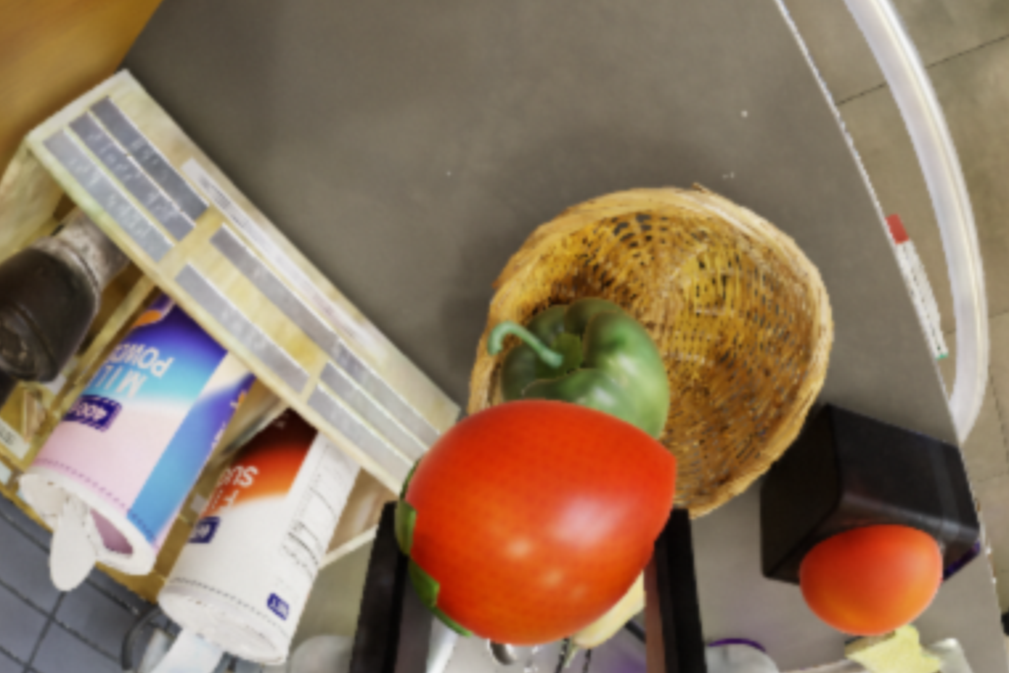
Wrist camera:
(1) I'm curious how wide the red fruit near (499, 523) is. Report lengths in centimetres. Number only.
Solution: 4.1
(2) Tell which is farther away: the red fruit near (499, 523) or the brown basket near (676, 271).
Solution: brown basket
